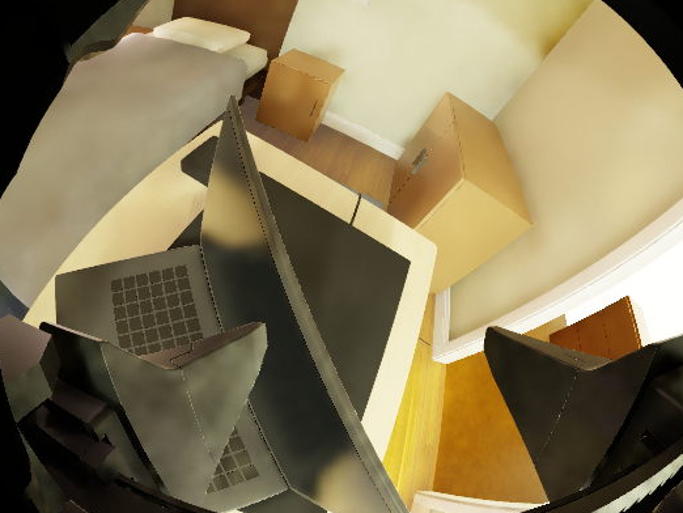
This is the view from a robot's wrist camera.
Question: Quick one: depth of point (233, 280)?
Answer: ~23.9 cm

Question: What's the camera's distance to point (444, 134)?
Answer: ~145.8 cm

Question: From this vantage point, how far off is point (480, 377)?
Answer: ~159.7 cm

Question: Does point (219, 259) fall at a range of less than 20 cm from the camera?
Answer: no

Question: So how far away from us is point (187, 102) in this picture?
Answer: ~112.9 cm

